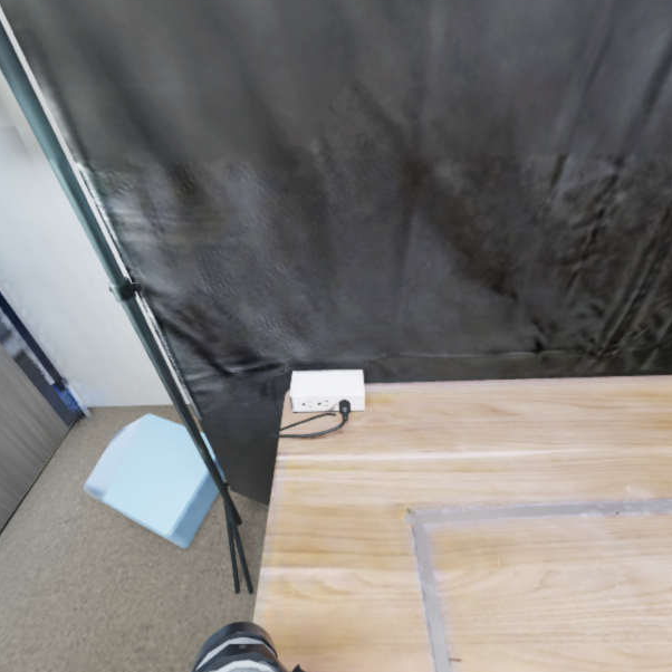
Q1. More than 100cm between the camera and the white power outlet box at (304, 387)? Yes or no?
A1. No

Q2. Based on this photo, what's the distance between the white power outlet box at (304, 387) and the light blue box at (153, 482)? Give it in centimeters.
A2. 91.4cm

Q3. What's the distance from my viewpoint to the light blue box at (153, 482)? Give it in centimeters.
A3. 123.9cm

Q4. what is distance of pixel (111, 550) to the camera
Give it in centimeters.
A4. 130.3cm

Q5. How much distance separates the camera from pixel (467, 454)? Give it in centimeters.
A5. 59.9cm

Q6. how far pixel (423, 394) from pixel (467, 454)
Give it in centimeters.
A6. 14.5cm

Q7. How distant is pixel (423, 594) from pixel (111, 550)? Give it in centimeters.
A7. 135.2cm

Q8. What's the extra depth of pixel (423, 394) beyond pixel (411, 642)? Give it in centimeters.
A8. 29.8cm

